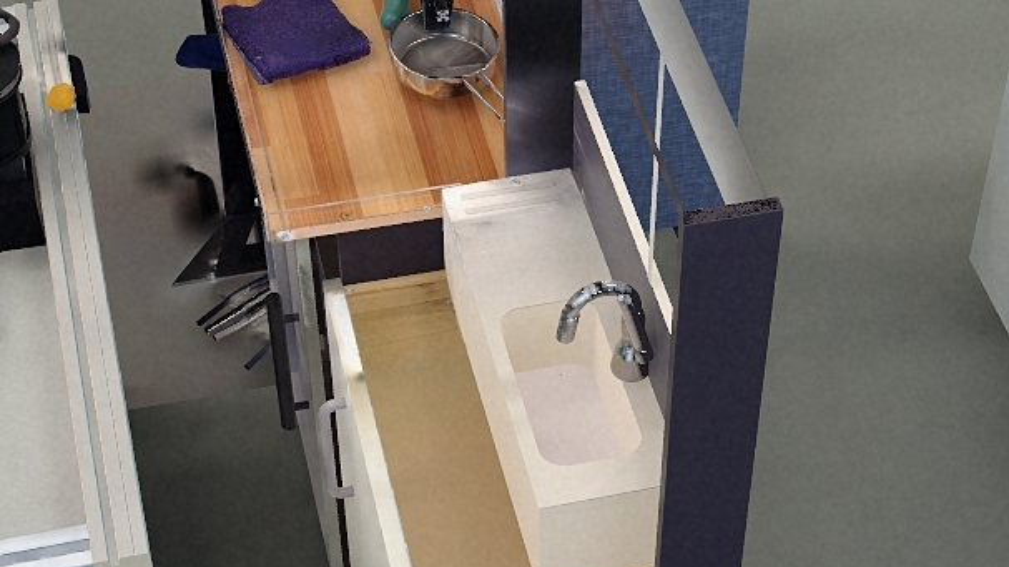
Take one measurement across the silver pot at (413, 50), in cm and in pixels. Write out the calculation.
Actual span ~ 9.7 cm
Opposite edges: (389, 35), (493, 68)
Span in the image = sqrt((493 - 389)**2 + (68 - 35)**2) = 109 px
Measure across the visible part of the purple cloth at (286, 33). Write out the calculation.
Actual span ~ 10.3 cm
Opposite edges: (234, 47), (347, 19)
Span in the image = sqrt((347 - 234)**2 + (47 - 19)**2) = 116 px
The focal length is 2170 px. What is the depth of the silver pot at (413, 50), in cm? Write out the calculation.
Depth = focal length * actual span / span in the image = 2170 * 9.7 / 109 = 193.1 cm
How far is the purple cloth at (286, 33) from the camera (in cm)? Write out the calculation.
Depth = focal length * actual span / span in the image = 2170 * 10.3 / 116 = 192.7 cm
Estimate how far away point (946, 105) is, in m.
2.732
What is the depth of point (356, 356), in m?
1.807
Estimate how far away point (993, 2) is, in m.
2.875
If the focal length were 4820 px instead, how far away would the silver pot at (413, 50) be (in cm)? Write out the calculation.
Depth = focal length * actual span / span in the image = 4820 * 9.7 / 109 = 428.9 cm
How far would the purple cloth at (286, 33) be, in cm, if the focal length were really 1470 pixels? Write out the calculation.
Depth = focal length * actual span / span in the image = 1470 * 10.3 / 116 = 130.5 cm
